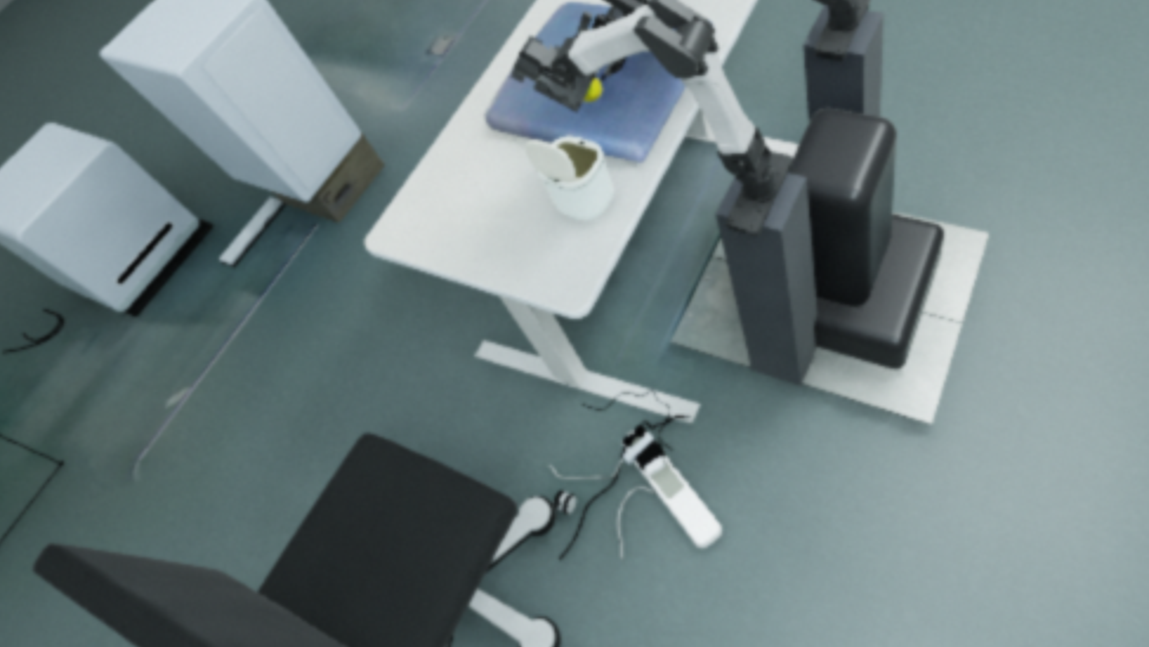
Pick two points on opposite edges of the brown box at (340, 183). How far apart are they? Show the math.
Real size ≈ 33.0 cm
Endpoints: (301, 209), (380, 158)
Size in the image = √((380 − 301)² + (209 − 158)²) = 94 px
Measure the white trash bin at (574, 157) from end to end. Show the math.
Real size ≈ 18.4 cm
Endpoints: (558, 139), (596, 216)
Size in the image = √((596 − 558)² + (216 − 139)²) = 86 px
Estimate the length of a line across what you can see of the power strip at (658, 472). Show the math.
Real size ≈ 34.7 cm
Endpoints: (627, 435), (714, 538)
Size in the image = √((714 − 627)² + (538 − 435)²) = 135 px
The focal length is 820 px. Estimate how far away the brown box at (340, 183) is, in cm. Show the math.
Distance = focal length × real size / size in the image = 820 × 33.0 / 94 = 287.9 cm
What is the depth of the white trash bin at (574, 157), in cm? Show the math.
Distance = focal length × real size / size in the image = 820 × 18.4 / 86 = 175.4 cm
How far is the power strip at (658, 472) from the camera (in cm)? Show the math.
Distance = focal length × real size / size in the image = 820 × 34.7 / 135 = 210.8 cm
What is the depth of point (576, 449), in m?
2.253
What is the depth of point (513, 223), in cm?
183.4
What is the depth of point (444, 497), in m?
1.741
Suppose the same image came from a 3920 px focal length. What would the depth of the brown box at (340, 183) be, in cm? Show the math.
Distance = focal length × real size / size in the image = 3920 × 33.0 / 94 = 1376.2 cm
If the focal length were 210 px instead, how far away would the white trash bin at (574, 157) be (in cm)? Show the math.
Distance = focal length × real size / size in the image = 210 × 18.4 / 86 = 44.9 cm
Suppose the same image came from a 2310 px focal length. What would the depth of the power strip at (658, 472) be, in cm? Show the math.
Distance = focal length × real size / size in the image = 2310 × 34.7 / 135 = 593.8 cm
